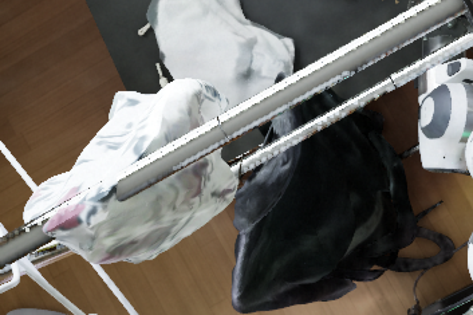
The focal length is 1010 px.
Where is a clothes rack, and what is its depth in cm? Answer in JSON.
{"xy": [403, 23], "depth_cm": 77.9}
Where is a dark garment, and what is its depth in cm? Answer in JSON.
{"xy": [332, 189], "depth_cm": 192.8}
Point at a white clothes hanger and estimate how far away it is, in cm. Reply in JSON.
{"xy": [16, 267], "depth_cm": 89.9}
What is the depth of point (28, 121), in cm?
254.5
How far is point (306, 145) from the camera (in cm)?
183.3
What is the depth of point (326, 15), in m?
1.993
